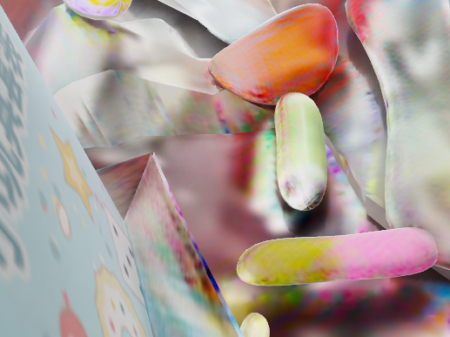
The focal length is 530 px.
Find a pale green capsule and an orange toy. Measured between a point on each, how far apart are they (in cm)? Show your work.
Pale green capsule: at (311, 166), depth ≈ 11.5 cm
Orange toy: at (310, 50), depth ≈ 14.0 cm
Difference in the image plane ≈ 2.9 cm
Depth difference = 14.0 - 11.5 = 2.5 cm
Total distance = √(difference in the image plane² + depth difference²) = √(2.9² + 2.5²) = 3.8 cm
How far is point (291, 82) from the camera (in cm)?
13.8
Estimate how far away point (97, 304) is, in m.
0.067
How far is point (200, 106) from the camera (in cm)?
14.3
